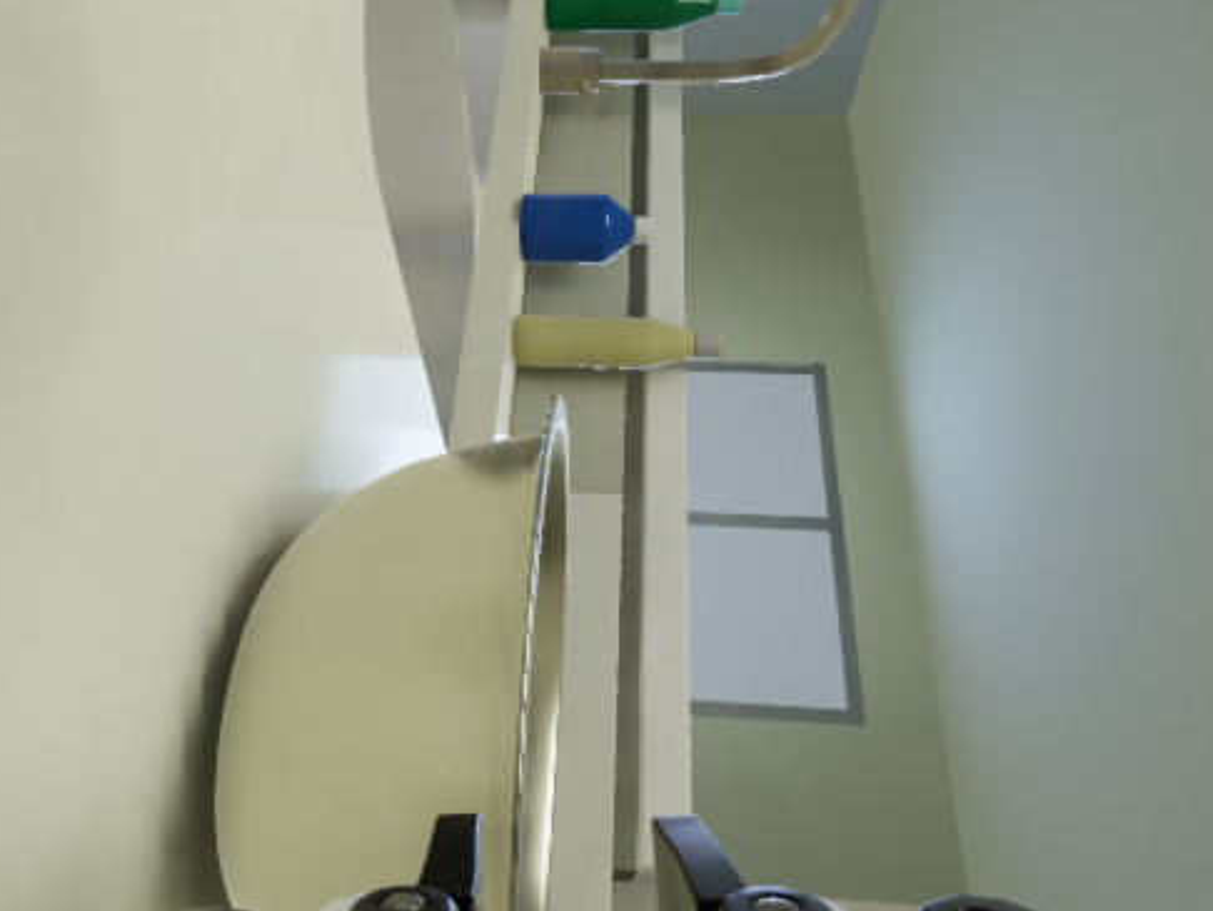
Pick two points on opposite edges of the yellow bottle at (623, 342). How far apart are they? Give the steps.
True size ≈ 20.0 cm
Opposite edges: (511, 340), (723, 345)
Size in the image = √((723 − 511)² + (345 − 340)²) = 212 px
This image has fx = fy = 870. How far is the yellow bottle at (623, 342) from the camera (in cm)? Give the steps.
Depth = focal length × true size / size in the image = 870 × 20.0 / 212 = 82.1 cm
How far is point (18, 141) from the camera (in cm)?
13.2
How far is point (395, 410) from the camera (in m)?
0.38
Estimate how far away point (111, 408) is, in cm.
16.0
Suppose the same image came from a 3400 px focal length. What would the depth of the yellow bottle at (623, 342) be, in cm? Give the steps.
Depth = focal length × true size / size in the image = 3400 × 20.0 / 212 = 320.8 cm
